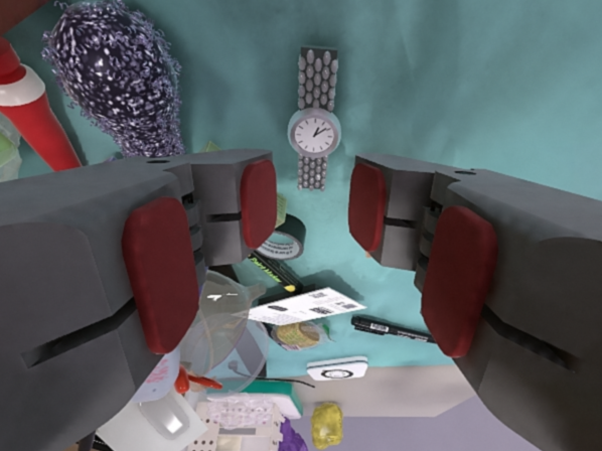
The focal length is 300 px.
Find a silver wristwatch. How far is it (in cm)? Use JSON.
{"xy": [312, 122], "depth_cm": 14.8}
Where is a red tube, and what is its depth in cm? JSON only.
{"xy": [11, 85], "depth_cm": 12.5}
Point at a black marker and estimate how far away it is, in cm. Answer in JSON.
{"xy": [400, 330], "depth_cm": 36.0}
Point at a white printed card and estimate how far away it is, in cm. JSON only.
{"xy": [315, 299], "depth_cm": 26.9}
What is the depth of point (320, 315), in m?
0.318
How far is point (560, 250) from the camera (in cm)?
4.3
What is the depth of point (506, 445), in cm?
153.9
